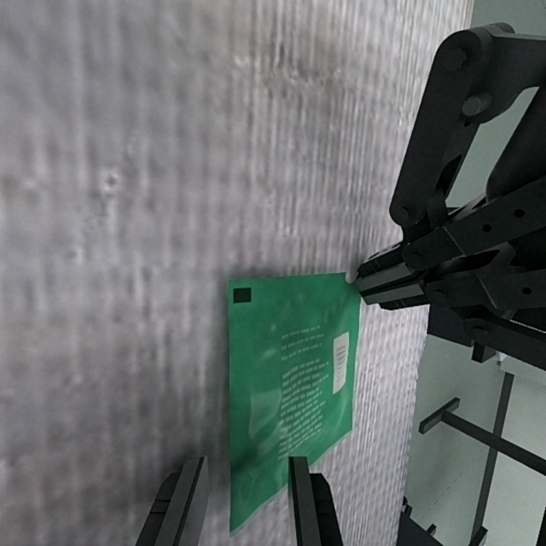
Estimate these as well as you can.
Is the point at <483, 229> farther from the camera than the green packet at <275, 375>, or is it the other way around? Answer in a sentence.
It would be the green packet at <275, 375>.
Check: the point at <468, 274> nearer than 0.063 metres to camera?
no
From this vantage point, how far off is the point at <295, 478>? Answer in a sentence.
Its depth is about 0.102 metres.
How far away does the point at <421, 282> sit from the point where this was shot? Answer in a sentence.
That's 0.126 metres.
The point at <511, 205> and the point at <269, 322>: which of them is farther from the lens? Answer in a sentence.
It would be the point at <269, 322>.
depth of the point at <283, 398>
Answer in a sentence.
That's 0.126 metres.
